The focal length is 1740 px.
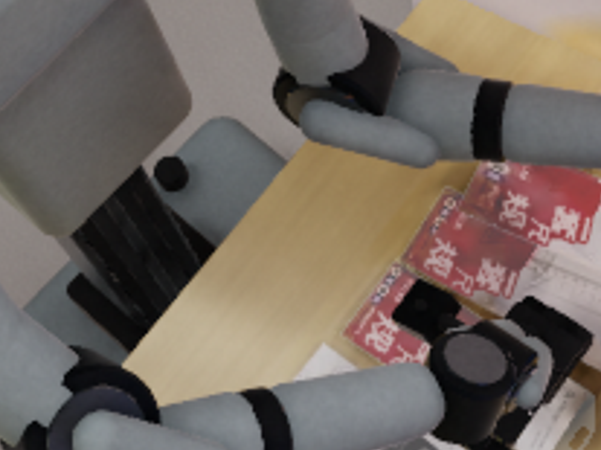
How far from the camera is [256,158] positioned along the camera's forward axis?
7.247 ft

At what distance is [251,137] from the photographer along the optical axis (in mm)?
2231

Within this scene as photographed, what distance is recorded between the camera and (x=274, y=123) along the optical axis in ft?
7.991

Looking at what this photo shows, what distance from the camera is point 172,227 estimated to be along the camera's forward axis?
6.185ft

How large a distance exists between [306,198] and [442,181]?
12.6 cm

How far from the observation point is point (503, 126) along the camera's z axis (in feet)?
4.262

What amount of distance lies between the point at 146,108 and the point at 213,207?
2.663 ft

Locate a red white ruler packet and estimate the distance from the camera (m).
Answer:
[515,195], 1.562 m

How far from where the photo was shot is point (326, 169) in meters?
1.602

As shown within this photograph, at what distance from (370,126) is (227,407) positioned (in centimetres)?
27.7

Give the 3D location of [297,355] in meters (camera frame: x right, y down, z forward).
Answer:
(-0.002, 0.115, 1.546)

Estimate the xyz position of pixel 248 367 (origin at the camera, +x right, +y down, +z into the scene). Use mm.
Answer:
(-46, 125, 1548)

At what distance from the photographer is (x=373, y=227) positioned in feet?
5.173

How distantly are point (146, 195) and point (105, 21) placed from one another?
0.547 meters

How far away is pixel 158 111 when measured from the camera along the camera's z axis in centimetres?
140.3
